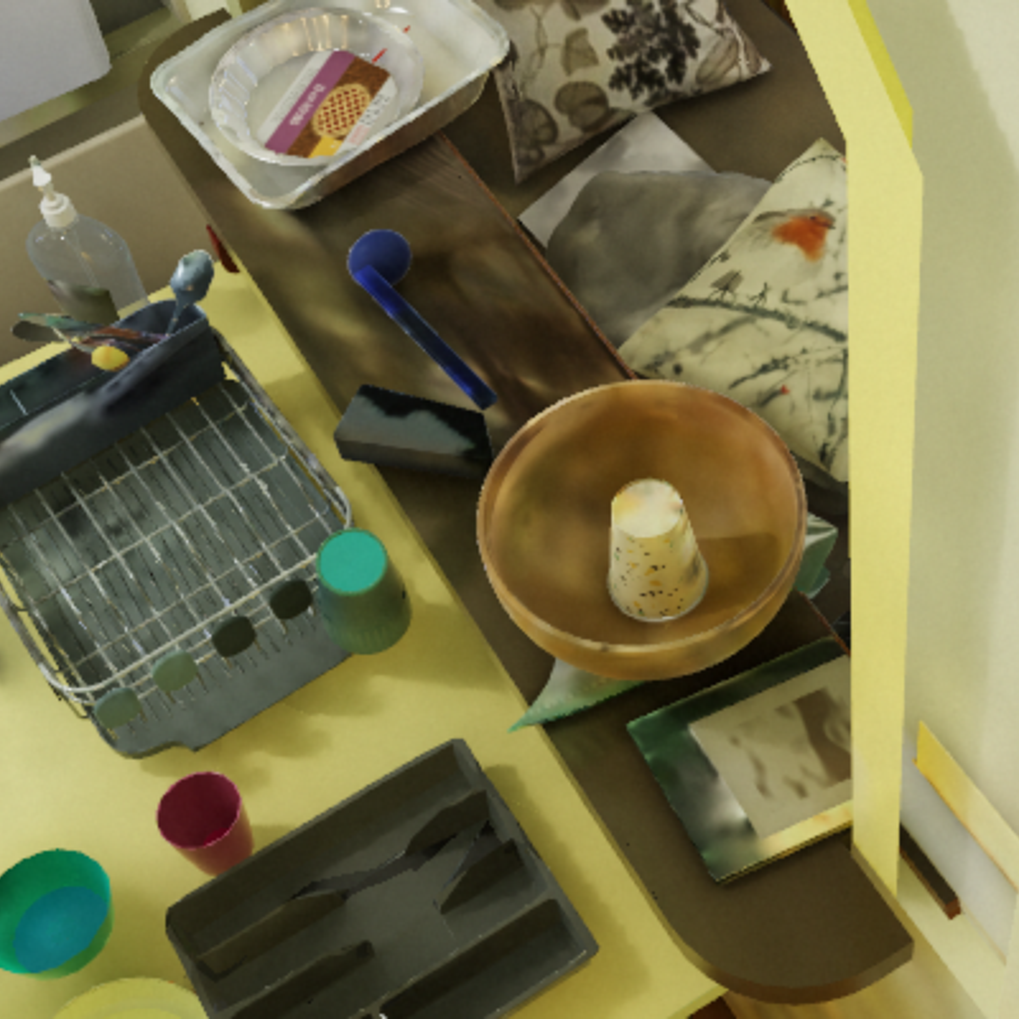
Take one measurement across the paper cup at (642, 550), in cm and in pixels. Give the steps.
Physical size: about 7.4 cm
Opposite edges: (611, 550), (697, 550)
Size in pixels = 697 - 611 = 86 px
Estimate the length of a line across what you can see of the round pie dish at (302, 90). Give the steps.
Physical size: about 22.6 cm
Opposite edges: (221, 131), (407, 38)
Size in pixels = sqrt((407 - 221)^2 + (131 - 38)^2) = 208 px
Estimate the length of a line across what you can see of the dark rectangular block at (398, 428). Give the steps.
Physical size: about 14.6 cm
Opposite edges: (341, 420), (491, 442)
Size in pixels = sqrt((491 - 341)^2 + (442 - 420)^2) = 152 px
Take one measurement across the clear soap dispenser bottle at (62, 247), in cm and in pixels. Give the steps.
Physical size: about 8.4 cm
Opposite edges: (35, 264), (101, 224)
Size in pixels = sqrt((101 - 35)^2 + (264 - 224)^2) = 77 px
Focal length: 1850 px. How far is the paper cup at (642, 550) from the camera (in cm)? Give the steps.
Depth = focal length * physical size / size in pixels = 1850 * 7.4 / 86 = 159.2 cm
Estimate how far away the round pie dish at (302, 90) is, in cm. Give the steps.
Depth = focal length * physical size / size in pixels = 1850 * 22.6 / 208 = 201.0 cm
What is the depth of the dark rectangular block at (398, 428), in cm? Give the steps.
Depth = focal length * physical size / size in pixels = 1850 * 14.6 / 152 = 177.7 cm
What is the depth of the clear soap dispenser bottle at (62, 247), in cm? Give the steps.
Depth = focal length * physical size / size in pixels = 1850 * 8.4 / 77 = 201.8 cm
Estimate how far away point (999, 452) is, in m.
1.000
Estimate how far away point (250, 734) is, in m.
1.783
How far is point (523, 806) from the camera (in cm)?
171.8
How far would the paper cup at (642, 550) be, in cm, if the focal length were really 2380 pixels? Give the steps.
Depth = focal length * physical size / size in pixels = 2380 * 7.4 / 86 = 204.8 cm
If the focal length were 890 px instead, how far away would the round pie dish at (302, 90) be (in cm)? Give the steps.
Depth = focal length * physical size / size in pixels = 890 * 22.6 / 208 = 96.7 cm
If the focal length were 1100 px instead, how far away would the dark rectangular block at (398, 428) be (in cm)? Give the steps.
Depth = focal length * physical size / size in pixels = 1100 * 14.6 / 152 = 105.7 cm
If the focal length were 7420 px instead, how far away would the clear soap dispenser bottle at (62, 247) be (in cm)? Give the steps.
Depth = focal length * physical size / size in pixels = 7420 * 8.4 / 77 = 809.5 cm
